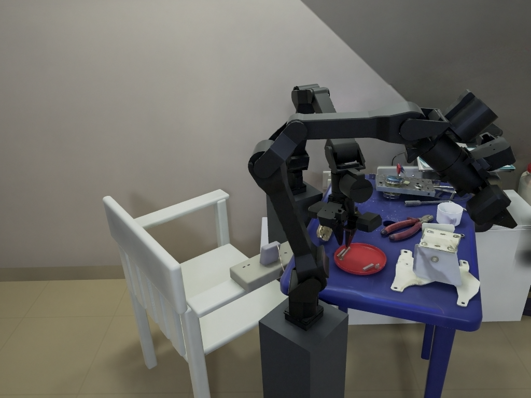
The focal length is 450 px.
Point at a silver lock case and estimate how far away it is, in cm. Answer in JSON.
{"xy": [392, 186], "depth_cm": 141.5}
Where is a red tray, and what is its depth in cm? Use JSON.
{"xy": [363, 253], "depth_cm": 118.0}
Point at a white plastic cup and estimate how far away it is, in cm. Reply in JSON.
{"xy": [455, 212], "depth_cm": 131.6}
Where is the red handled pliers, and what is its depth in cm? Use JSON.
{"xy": [419, 223], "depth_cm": 127.9}
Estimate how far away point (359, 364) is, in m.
1.755
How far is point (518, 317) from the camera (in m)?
1.914
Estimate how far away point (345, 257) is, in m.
1.168
